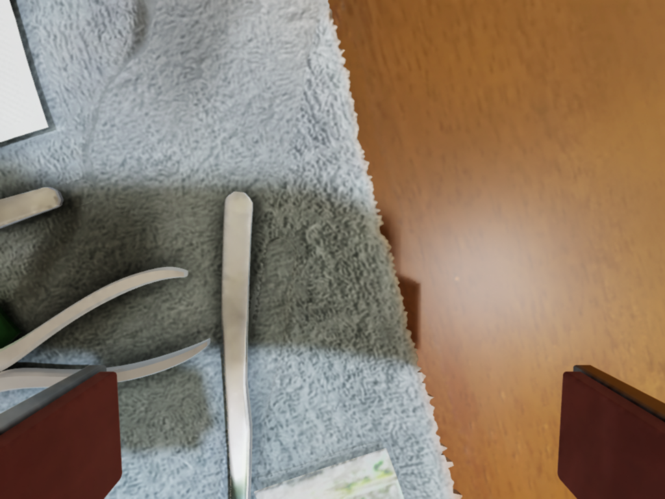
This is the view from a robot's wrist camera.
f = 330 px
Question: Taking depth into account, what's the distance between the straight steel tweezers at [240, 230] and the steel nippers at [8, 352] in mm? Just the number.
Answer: 86

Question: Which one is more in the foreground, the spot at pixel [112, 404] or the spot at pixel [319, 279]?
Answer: spot at pixel [112, 404]

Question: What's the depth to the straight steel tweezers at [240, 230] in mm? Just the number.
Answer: 106

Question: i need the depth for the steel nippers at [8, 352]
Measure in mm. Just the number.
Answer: 108

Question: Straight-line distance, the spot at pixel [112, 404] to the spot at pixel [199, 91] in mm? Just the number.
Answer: 92

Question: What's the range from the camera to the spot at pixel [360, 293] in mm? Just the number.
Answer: 108

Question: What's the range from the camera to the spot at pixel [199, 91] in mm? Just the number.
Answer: 108

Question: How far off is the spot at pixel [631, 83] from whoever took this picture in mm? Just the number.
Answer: 115

